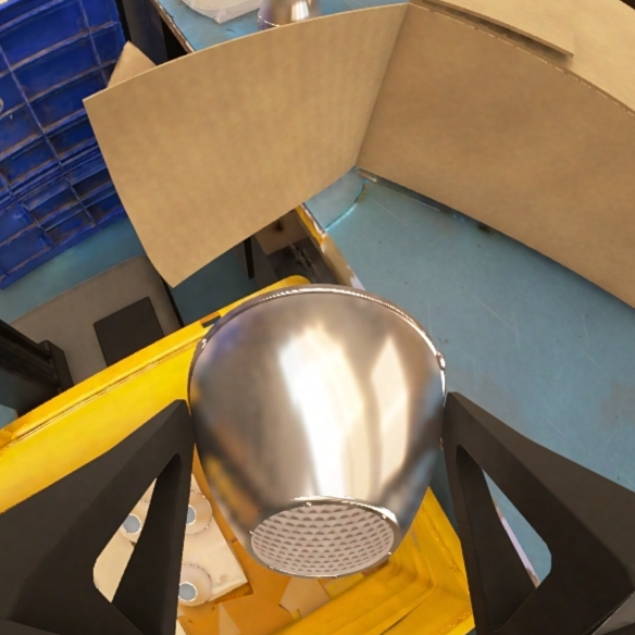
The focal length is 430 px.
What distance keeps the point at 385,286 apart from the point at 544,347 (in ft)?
0.474

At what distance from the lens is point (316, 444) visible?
7.5cm

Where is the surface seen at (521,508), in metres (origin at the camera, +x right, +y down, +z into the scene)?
(0.037, 0.034, 0.068)

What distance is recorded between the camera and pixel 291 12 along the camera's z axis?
371 mm

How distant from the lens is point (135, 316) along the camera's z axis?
92.7cm

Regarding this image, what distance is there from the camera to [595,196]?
0.273 meters

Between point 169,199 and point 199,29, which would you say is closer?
point 169,199

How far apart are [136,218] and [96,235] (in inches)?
45.61

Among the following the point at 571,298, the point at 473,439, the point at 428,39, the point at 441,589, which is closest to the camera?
the point at 473,439

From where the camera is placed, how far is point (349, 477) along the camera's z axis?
2.84 inches

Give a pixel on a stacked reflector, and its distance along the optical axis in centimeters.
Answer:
[291,4], 36.5 centimeters

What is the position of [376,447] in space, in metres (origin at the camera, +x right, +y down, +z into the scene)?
(0.011, 0.024, 0.077)

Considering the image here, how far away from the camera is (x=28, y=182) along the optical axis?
90.2 cm

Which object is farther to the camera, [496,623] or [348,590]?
[348,590]

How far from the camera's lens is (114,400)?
420mm

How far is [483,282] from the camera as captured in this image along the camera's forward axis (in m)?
0.343

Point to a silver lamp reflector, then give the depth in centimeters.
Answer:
(303, 439), 7.5 centimeters

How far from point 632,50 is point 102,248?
4.337 feet

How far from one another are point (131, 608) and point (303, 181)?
0.961ft
